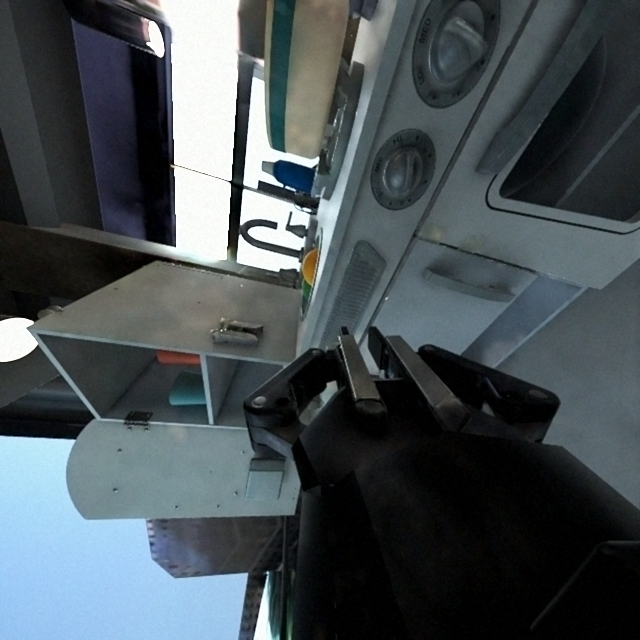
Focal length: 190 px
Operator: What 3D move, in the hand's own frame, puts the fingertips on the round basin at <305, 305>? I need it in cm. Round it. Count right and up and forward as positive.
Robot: -7, -3, 22
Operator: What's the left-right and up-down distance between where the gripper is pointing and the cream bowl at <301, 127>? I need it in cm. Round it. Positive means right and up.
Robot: -5, 19
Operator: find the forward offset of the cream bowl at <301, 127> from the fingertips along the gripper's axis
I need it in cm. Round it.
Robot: 9
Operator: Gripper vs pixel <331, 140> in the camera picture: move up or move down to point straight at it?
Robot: up
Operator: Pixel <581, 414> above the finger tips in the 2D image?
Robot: No.
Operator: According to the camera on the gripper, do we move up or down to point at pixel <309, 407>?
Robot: down
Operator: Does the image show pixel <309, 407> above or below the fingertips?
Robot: Below.
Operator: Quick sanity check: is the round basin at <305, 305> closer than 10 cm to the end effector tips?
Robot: No.
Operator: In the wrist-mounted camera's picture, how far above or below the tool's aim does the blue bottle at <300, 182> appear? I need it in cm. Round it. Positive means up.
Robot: 20
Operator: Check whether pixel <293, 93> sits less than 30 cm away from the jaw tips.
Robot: Yes.
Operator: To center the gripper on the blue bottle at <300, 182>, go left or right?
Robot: left
